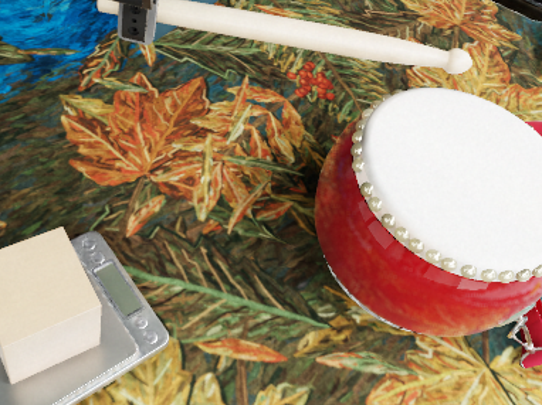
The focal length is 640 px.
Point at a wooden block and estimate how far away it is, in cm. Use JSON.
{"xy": [46, 285], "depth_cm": 38.0}
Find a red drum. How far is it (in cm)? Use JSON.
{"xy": [443, 245], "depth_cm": 40.2}
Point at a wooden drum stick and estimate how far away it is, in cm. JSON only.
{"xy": [369, 41], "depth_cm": 37.5}
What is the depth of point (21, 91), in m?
0.573
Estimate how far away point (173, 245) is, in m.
0.500
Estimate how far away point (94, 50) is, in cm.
61.9
